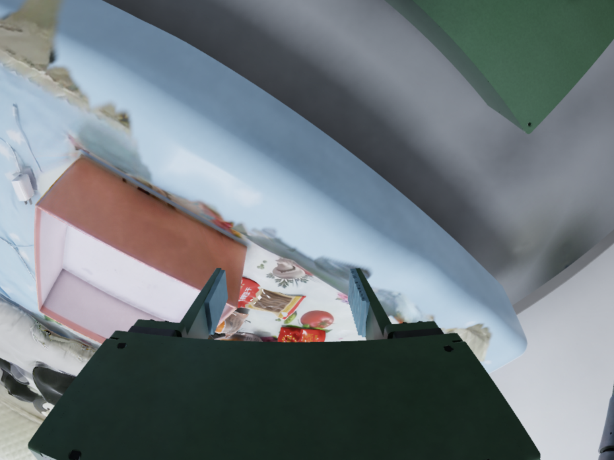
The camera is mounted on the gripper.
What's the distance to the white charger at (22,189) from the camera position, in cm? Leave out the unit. 35.1
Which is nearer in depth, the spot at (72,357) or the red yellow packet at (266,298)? red yellow packet at (266,298)
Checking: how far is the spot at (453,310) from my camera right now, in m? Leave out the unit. 0.604
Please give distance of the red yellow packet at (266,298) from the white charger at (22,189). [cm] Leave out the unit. 46.2
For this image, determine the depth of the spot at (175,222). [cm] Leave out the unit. 40.4
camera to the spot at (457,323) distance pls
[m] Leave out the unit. 0.645
